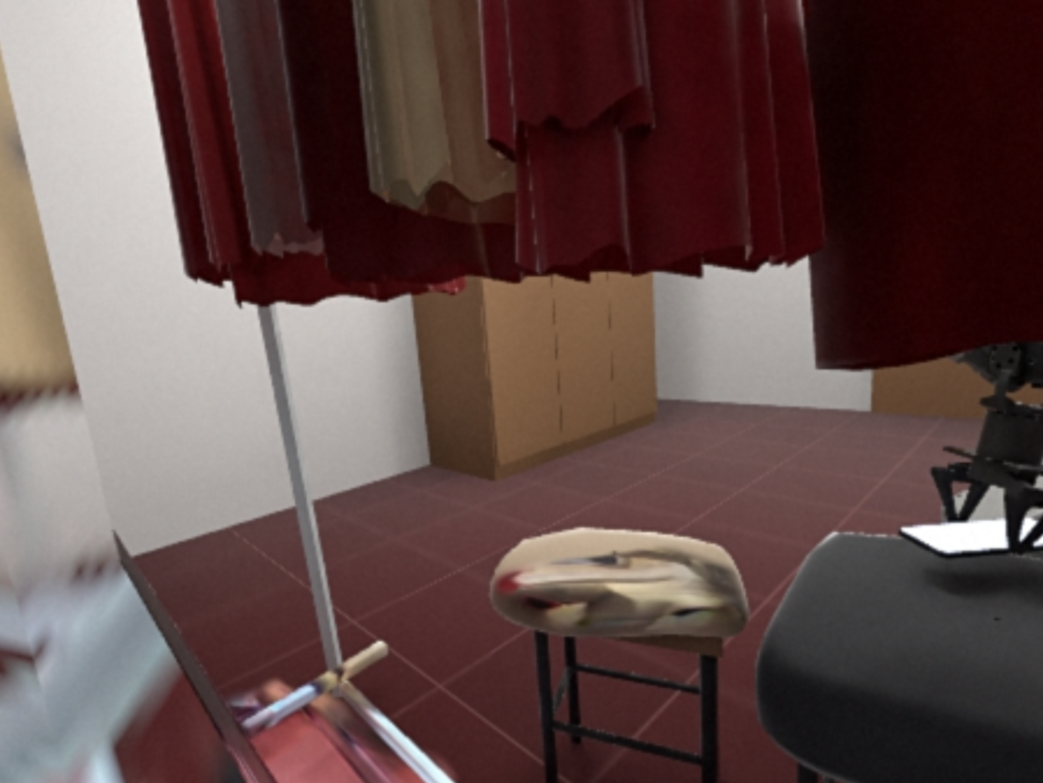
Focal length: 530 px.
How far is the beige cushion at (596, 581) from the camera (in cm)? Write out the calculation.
True span ≈ 34.8 cm
Opposite edges: (492, 580), (743, 584)
Apparent span = √((743 − 492)² + (584 − 580)²) = 251 px
Depth = focal length × true span / apparent span = 530 × 34.8 / 251 = 73.5 cm
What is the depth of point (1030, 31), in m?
0.351
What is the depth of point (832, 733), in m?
0.499
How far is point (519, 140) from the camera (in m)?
0.316
